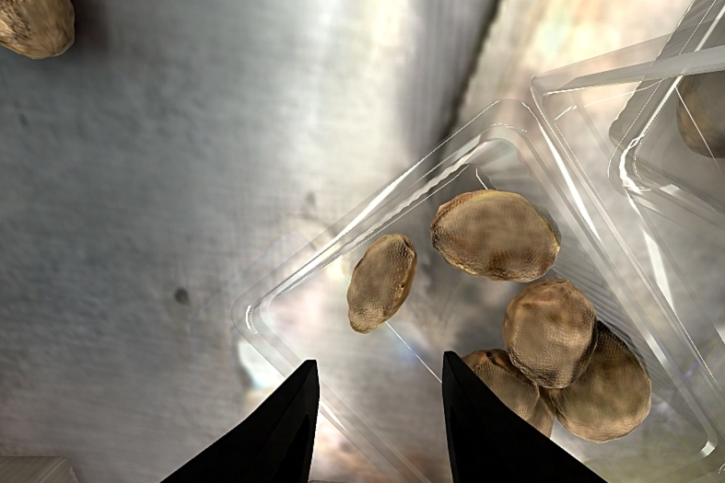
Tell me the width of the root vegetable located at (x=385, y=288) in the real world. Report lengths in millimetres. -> The root vegetable located at (x=385, y=288) is roughly 24 mm across.
